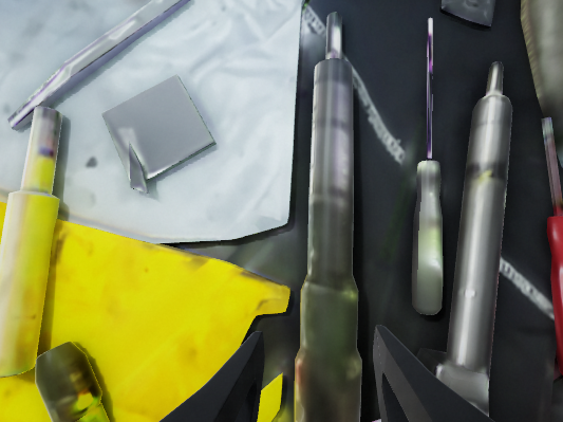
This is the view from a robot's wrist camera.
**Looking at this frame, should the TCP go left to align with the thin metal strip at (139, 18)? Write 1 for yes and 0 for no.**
1

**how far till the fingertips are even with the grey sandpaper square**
approx. 6.2 centimetres

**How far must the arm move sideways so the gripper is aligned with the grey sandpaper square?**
left: 7.0 centimetres

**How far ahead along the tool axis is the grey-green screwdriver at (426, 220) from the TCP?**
approx. 4.3 centimetres

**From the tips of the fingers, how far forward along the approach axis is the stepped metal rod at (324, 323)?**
approx. 1.5 centimetres

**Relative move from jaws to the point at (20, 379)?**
left: 13.5 centimetres, then down: 3.8 centimetres, then forward: 1.6 centimetres

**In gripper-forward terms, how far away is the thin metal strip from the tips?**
approx. 8.7 centimetres

